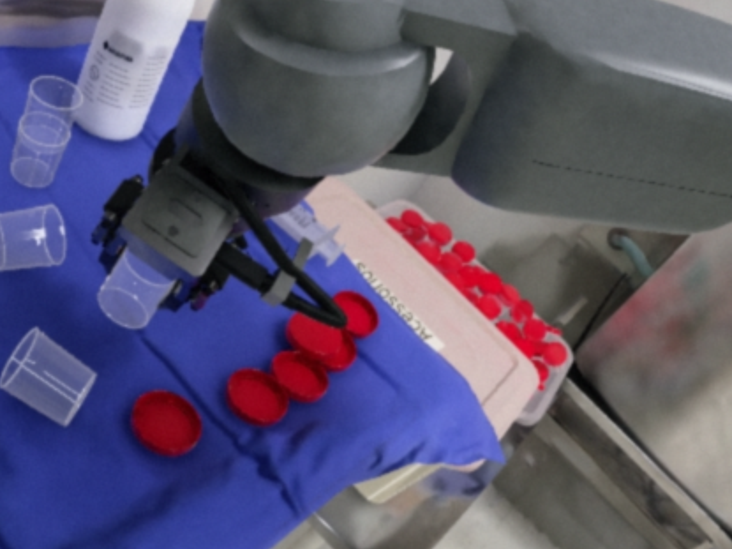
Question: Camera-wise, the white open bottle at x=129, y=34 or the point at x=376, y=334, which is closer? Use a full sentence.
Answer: Of the white open bottle at x=129, y=34 and the point at x=376, y=334, the lower depth value goes to the white open bottle at x=129, y=34.

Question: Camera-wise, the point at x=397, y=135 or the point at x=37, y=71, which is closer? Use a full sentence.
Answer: Of the point at x=397, y=135 and the point at x=37, y=71, the lower depth value goes to the point at x=397, y=135.

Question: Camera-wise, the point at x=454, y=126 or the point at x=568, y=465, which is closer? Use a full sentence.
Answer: Of the point at x=454, y=126 and the point at x=568, y=465, the lower depth value goes to the point at x=454, y=126.

